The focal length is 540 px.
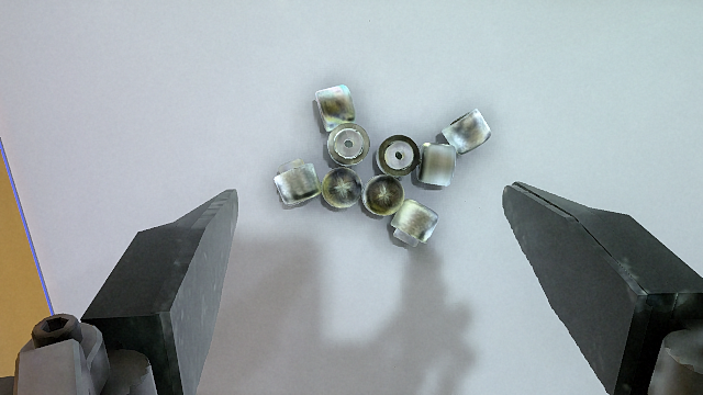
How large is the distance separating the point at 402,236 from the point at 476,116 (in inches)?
1.95

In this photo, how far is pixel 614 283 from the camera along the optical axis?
0.279 ft

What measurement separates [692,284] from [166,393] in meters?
0.081

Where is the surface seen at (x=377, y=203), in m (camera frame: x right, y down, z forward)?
(0.009, 0.002, 0.191)

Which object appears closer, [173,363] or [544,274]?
[173,363]

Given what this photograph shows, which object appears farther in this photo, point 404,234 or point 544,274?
point 404,234

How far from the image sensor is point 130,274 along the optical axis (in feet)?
0.279

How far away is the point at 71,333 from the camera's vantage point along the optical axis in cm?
6.5

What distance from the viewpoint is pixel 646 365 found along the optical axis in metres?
0.085

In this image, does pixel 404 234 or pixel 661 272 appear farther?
pixel 404 234

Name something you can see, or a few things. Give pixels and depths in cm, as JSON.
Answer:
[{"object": "short silver cylinder", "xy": [331, 103], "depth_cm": 18.7}]

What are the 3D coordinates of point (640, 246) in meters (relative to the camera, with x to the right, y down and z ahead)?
(0.049, 0.008, 0.092)

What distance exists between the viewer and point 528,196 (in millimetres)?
120

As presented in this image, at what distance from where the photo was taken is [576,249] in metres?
0.098

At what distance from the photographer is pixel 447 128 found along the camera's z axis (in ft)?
0.628

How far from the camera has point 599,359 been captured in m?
0.091

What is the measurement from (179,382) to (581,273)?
0.070 meters
